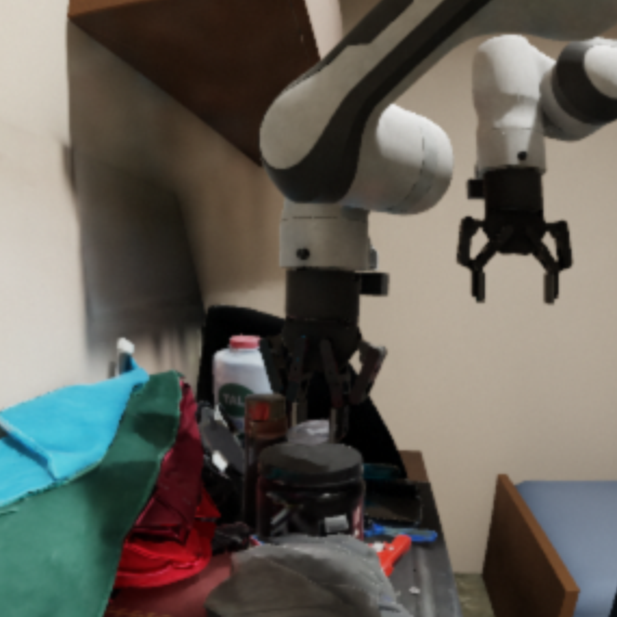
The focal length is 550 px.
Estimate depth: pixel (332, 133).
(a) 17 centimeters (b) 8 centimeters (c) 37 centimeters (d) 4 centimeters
(c)
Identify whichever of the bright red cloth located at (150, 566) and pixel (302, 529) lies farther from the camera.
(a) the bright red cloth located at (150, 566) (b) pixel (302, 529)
(b)
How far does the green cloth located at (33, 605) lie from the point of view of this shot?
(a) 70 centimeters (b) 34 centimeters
(b)
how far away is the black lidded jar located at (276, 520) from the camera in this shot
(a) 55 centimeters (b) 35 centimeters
(a)
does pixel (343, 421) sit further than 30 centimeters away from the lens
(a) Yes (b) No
(a)
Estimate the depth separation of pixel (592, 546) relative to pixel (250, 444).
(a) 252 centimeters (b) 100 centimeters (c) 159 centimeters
(b)
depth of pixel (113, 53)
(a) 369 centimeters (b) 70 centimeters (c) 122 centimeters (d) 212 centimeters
(b)
